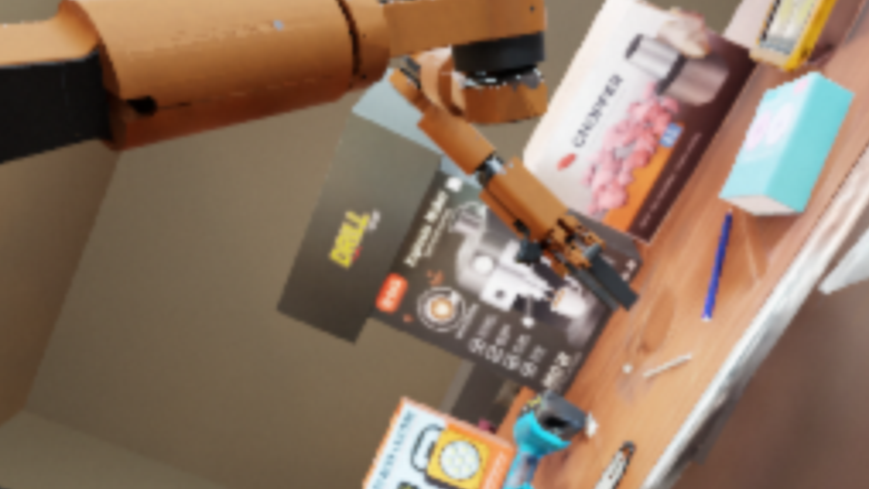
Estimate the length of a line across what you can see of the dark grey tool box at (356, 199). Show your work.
True size ≈ 12.9 cm
Edge pixels: (321, 184), (409, 224)
Size in the image = √((409 - 321)² + (224 - 184)²) = 97 px
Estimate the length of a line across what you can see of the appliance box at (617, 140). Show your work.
True size ≈ 30.8 cm
Edge pixels: (575, 211), (694, 13)
Size in the image = √((694 - 575)² + (211 - 13)²) = 231 px
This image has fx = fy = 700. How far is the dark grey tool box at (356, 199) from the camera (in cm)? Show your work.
Distance from the camera = focal length · true size / size in the image = 700 · 12.9 / 97 = 93.1 cm
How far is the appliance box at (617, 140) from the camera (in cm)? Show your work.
Distance from the camera = focal length · true size / size in the image = 700 · 30.8 / 231 = 93.3 cm
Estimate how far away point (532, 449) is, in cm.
96.0
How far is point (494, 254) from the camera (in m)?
1.005
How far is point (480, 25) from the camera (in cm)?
42.9
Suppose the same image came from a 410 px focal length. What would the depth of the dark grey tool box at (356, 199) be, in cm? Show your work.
Distance from the camera = focal length · true size / size in the image = 410 · 12.9 / 97 = 54.5 cm
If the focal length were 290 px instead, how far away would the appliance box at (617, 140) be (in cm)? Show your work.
Distance from the camera = focal length · true size / size in the image = 290 · 30.8 / 231 = 38.7 cm
